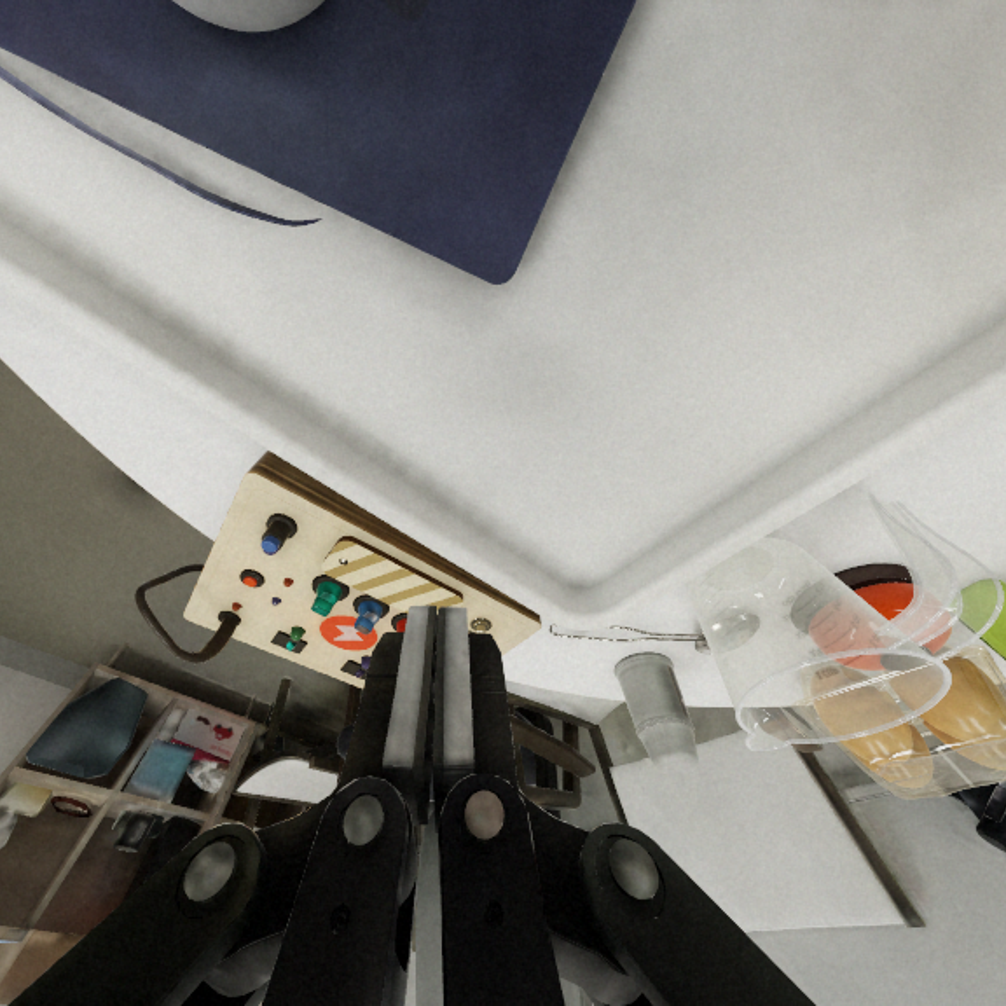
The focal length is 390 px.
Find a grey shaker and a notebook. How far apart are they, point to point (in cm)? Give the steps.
Grey shaker: pixel (671, 753), depth: about 25.8 cm
Notebook: pixel (468, 161), depth: about 12.3 cm
Gap in the image plane: about 30.4 cm
Depth gap = 25.8 - 12.3 = 13.5 cm
Straight-line distance = sqrt(gap in the image plane^2 + depth gap^2) = sqrt(30.4^2 + 13.5^2) = 33.3 cm
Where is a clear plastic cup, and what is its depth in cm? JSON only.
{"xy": [792, 638], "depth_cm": 17.5}
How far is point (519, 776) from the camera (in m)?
0.833
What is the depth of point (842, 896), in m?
0.692
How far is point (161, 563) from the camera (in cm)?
137.5
